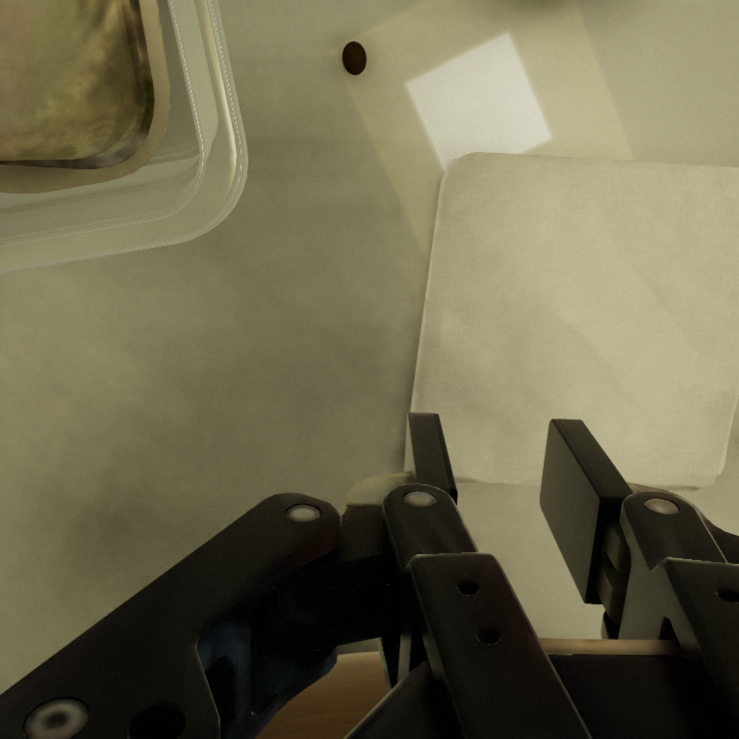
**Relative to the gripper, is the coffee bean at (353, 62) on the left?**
yes

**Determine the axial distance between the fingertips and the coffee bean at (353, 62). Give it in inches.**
approx. 5.0 inches

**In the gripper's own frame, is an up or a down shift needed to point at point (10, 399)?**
down

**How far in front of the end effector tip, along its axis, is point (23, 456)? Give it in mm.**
approx. 126 millimeters

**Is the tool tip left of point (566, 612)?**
yes

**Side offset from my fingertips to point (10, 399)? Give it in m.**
0.165 meters left

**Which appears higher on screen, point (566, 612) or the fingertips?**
the fingertips

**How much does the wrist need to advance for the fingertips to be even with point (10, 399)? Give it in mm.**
approx. 127 millimeters

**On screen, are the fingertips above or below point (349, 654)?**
above

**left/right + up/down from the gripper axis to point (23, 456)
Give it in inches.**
6.4 inches left and 2.3 inches down

